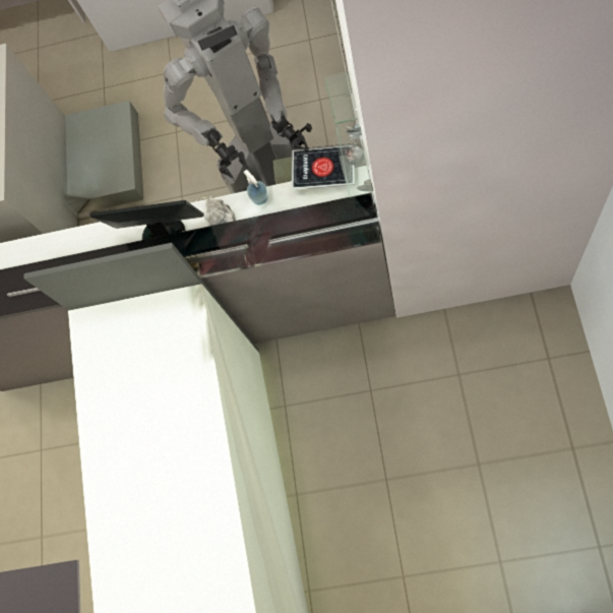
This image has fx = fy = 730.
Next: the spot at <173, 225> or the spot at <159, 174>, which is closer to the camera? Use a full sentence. From the camera's viewpoint, the closer of the spot at <173, 225> and the spot at <159, 174> is the spot at <173, 225>.
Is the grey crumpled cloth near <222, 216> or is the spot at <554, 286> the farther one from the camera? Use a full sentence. Between the spot at <554, 286> and the grey crumpled cloth near <222, 216>, the one that lies farther from the camera is the spot at <554, 286>.
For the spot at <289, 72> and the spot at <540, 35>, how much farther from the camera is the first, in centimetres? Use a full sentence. Depth-wise, the spot at <289, 72> exceeds the spot at <540, 35> by 299 centimetres.
